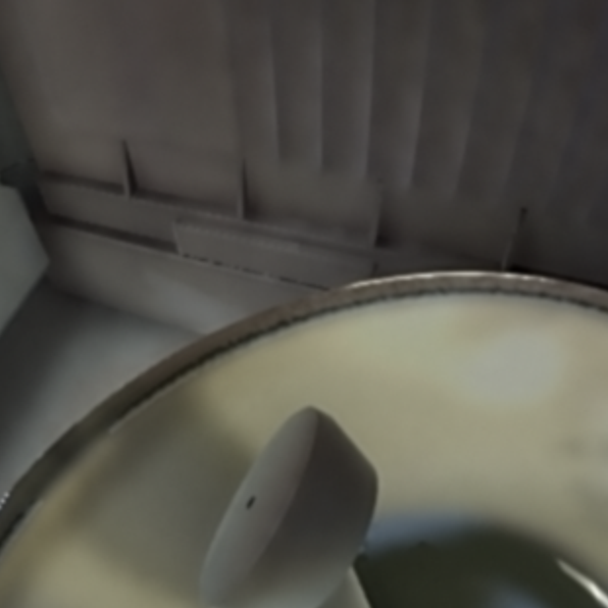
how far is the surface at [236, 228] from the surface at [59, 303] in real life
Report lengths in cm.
The segment joining the surface at [59, 303] and the surface at [236, 228] has a length of 9.1 centimetres.
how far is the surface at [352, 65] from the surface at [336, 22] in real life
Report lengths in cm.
The segment joining the surface at [336, 22] and the surface at [352, 65] has a length of 1.1 centimetres.
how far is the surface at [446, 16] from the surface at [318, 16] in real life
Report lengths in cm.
The segment joining the surface at [318, 16] and the surface at [446, 16] has a length of 2.6 centimetres.
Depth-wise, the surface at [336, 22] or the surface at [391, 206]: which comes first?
Of the two, the surface at [336, 22] and the surface at [391, 206], the one nearest the camera is the surface at [336, 22].
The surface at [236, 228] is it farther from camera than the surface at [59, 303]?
no
